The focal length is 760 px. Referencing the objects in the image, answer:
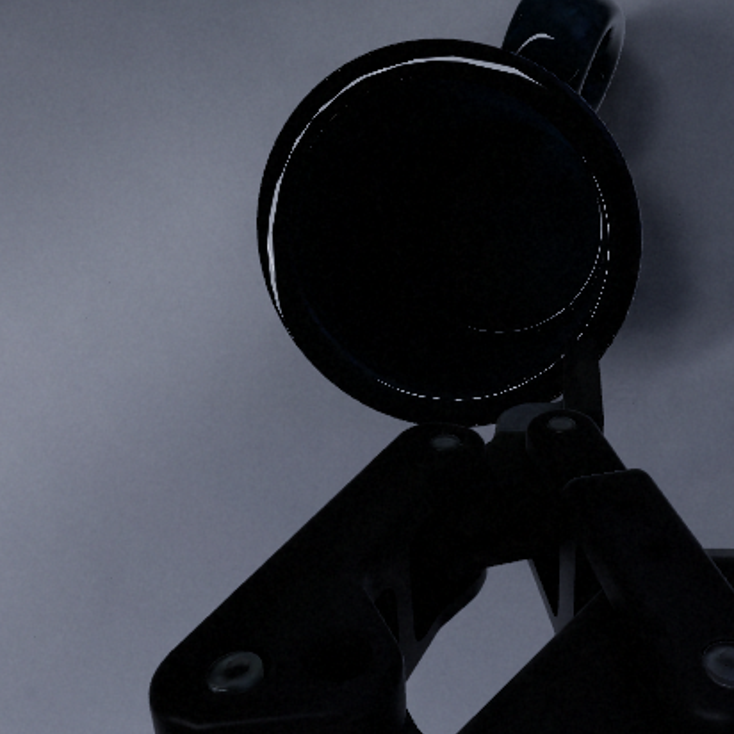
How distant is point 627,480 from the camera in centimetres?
9.6

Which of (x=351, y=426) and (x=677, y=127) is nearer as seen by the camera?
(x=677, y=127)

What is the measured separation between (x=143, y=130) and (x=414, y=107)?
14.3 cm

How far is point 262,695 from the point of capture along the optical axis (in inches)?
3.15

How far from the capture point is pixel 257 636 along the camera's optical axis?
8.7 cm

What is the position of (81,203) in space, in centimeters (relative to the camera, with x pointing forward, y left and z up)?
(34.4, 10.7, 6.7)

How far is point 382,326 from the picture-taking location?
9.74 inches

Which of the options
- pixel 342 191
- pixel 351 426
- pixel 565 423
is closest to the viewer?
pixel 565 423

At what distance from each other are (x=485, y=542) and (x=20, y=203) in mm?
292

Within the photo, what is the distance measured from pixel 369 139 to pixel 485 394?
0.09m

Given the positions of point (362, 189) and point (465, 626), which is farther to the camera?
point (465, 626)

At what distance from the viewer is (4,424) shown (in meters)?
0.38

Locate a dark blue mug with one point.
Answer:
[430,301]

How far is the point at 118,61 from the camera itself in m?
0.33

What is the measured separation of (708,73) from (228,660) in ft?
0.83

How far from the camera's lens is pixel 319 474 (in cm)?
33.2

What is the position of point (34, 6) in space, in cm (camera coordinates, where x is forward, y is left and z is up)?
(33.4, 12.2, 14.3)

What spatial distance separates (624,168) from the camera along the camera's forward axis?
182mm
